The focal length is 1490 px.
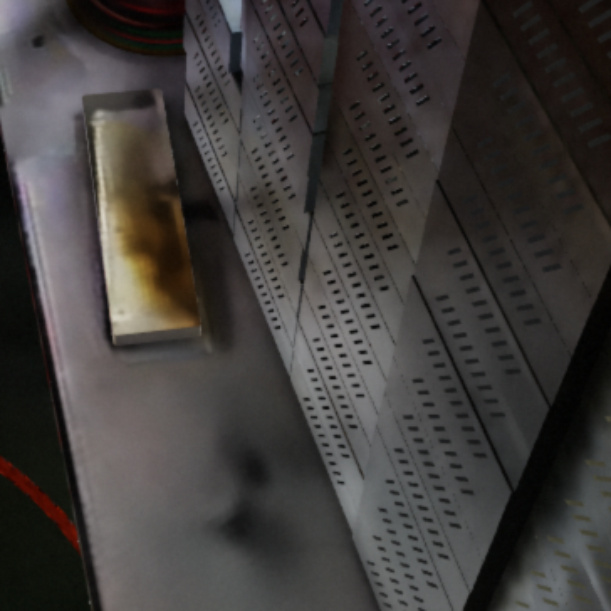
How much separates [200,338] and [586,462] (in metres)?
0.356

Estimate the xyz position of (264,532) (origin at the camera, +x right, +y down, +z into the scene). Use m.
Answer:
(-0.020, 0.111, 0.735)

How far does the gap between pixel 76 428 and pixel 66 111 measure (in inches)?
8.37

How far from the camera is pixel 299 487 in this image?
0.750 meters

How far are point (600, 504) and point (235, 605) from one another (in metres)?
0.290

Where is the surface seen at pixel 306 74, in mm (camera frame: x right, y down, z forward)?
(0, -95, 610)

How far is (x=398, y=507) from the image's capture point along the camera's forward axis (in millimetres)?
640

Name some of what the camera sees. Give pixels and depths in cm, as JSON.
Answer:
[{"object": "flat rectangular block", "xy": [148, 202], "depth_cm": 82.6}]

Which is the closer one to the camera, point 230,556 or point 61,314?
point 230,556

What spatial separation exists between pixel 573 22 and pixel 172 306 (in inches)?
17.15

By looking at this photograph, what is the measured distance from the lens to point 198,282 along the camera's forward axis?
32.01 inches

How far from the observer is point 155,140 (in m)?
0.851

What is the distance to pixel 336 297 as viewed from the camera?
2.177ft

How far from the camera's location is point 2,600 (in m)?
1.295

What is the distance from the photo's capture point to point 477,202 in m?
0.474

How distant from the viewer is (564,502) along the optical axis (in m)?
0.492
